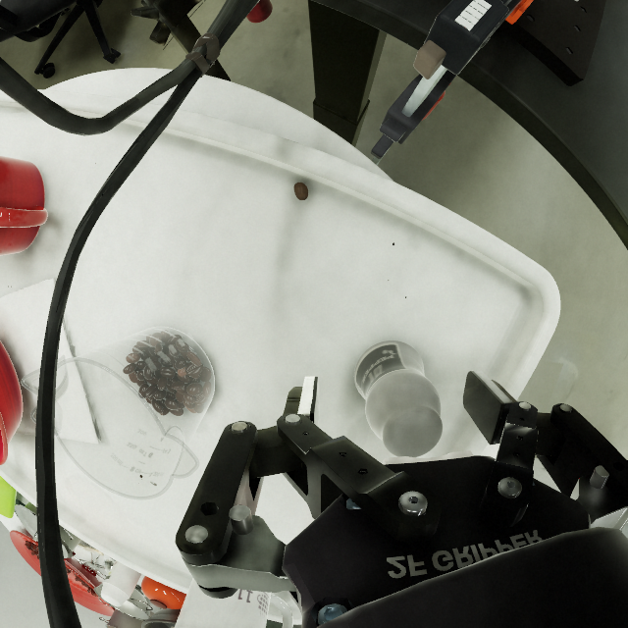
Operator: Find which of the spot at [285, 284] and the grey shaker at [391, 417] lies farther from the camera.
Robot: the spot at [285, 284]
Operator: The clear jug at [154, 378] or the office chair at [99, 32], which one's closer?
Robot: the clear jug
Operator: For my depth test, please say which of the spot at [198, 253] and the spot at [473, 230] is the farther object.
Robot: the spot at [198, 253]
Operator: If you measured straight from the grey shaker at [391, 417] to the office chair at [99, 32] with a ruler, what would you get? [inches] Round it.
Robot: 55 inches
